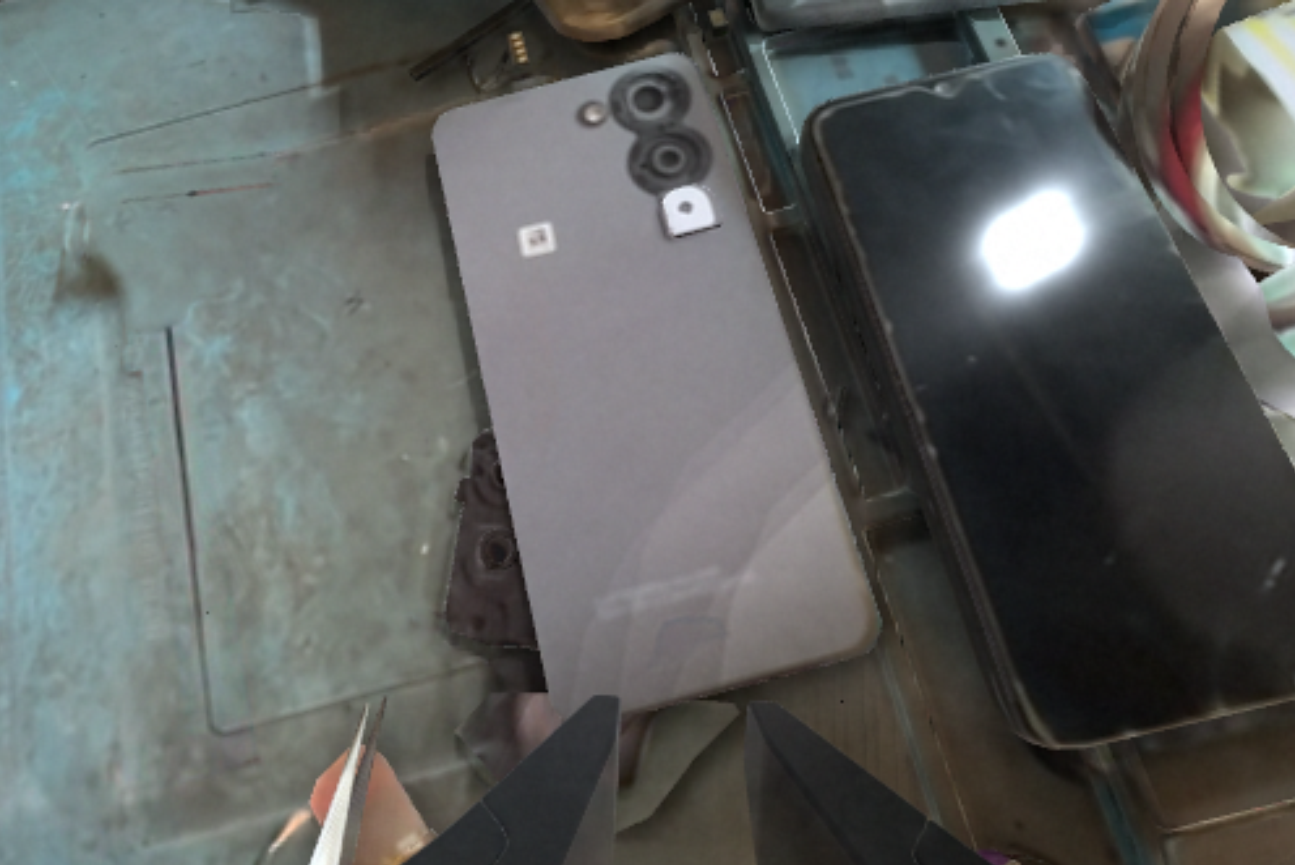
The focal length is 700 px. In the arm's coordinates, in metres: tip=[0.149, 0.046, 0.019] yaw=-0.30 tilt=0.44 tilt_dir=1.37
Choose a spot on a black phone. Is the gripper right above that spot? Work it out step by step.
Black phone: at (1126, 552)
Where the gripper would land: (678, 703)
Offset right in the image ≈ 0.087 m
Offset up in the image ≈ 0.032 m
Image right, in the arm's axes = (cos(yaw), sin(yaw)) = (cos(-0.30), sin(-0.30)) = (0.955, -0.296)
Image up, in the arm's axes = (-sin(yaw), cos(yaw)) = (0.296, 0.955)
Move = offset right * image right + offset up * image up = 0.087 * (0.955, -0.296) + 0.032 * (0.296, 0.955) = (0.093, 0.005) m
Target = tip + move = (0.149, 0.046) + (0.093, 0.005) = (0.242, 0.051) m
Length of the move = sqrt(0.093^2 + 0.005^2) = 0.093 m
Lined up (within 0.02 m)? 0.093 >= 0.02, so no
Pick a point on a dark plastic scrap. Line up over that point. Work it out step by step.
Dark plastic scrap: at (481, 581)
Where the gripper would land: (678, 703)
Offset right in the image ≈ -0.045 m
Offset up in the image ≈ 0.025 m
Image right, in the arm's axes = (cos(yaw), sin(yaw)) = (cos(-0.30), sin(-0.30)) = (0.955, -0.296)
Image up, in the arm's axes = (-sin(yaw), cos(yaw)) = (0.296, 0.955)
Move = offset right * image right + offset up * image up = -0.045 * (0.955, -0.296) + 0.025 * (0.296, 0.955) = (-0.036, 0.037) m
Target = tip + move = (0.149, 0.046) + (-0.036, 0.037) = (0.113, 0.083) m
Length of the move = sqrt((-0.036)^2 + 0.037^2) = 0.052 m
Lined up before the move (within 0.02 m)? 0.052 >= 0.02, so no
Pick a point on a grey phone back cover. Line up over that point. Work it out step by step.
Grey phone back cover: at (734, 500)
Where the gripper would land: (678, 703)
Offset right in the image ≈ 0.012 m
Offset up in the image ≈ 0.043 m
Image right, in the arm's axes = (cos(yaw), sin(yaw)) = (cos(-0.30), sin(-0.30)) = (0.955, -0.296)
Image up, in the arm's axes = (-sin(yaw), cos(yaw)) = (0.296, 0.955)
Move = offset right * image right + offset up * image up = 0.012 * (0.955, -0.296) + 0.043 * (0.296, 0.955) = (0.024, 0.038) m
Target = tip + move = (0.149, 0.046) + (0.024, 0.038) = (0.173, 0.084) m
Length of the move = sqrt(0.024^2 + 0.038^2) = 0.045 m
Lined up before the move (within 0.02 m)? 0.045 >= 0.02, so no
